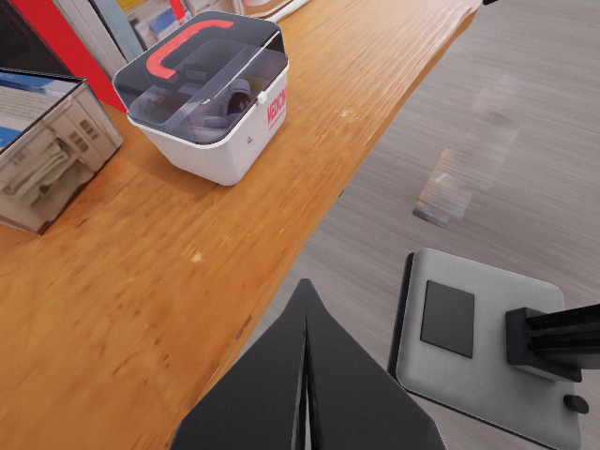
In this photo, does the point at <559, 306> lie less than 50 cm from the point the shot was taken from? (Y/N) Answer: N
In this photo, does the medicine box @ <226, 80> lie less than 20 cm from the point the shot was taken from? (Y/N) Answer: N
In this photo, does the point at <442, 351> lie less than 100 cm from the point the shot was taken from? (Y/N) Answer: Y
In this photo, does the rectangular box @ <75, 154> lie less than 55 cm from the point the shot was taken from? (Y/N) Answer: Y
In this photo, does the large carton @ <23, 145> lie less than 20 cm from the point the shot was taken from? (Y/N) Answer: N
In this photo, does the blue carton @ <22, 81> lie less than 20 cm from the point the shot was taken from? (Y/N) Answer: N
